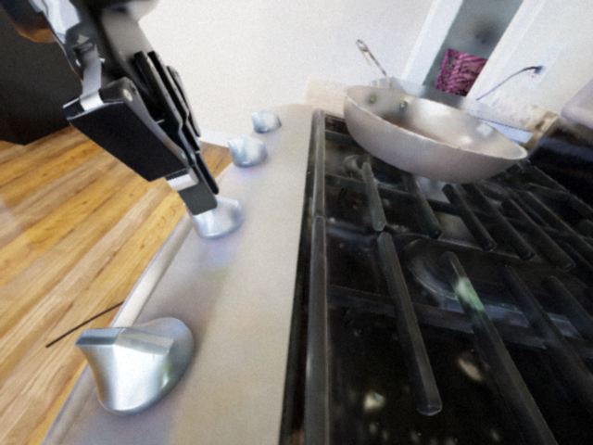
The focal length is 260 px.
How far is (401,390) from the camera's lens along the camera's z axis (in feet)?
0.57

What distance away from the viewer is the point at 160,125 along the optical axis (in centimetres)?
16.3

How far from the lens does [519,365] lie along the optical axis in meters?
0.21

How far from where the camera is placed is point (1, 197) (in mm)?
1342

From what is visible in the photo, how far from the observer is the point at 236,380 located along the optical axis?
128 millimetres

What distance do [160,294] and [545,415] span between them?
11.27 inches

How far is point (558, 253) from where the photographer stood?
27.5 cm

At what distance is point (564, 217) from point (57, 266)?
166.7 centimetres

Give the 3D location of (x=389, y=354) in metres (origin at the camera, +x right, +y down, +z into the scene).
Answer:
(0.070, 0.099, 0.192)

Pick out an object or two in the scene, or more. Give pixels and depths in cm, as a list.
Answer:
- stove knob (224, 212): 21.5 cm
- stove grate (559, 227): 33.3 cm
- metal frying pan (399, 143): 30.1 cm

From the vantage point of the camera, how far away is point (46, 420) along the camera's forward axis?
2.496 ft

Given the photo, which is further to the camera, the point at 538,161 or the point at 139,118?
the point at 538,161

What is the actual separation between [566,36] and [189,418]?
1.14 meters

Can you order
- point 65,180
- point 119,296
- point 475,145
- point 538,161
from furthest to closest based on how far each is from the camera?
point 65,180, point 119,296, point 538,161, point 475,145

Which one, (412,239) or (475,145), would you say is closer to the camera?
(412,239)

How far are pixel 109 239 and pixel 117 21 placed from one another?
1.44 m

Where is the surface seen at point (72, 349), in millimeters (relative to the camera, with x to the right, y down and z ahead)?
(-790, 450, 906)

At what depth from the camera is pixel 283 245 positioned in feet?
0.67
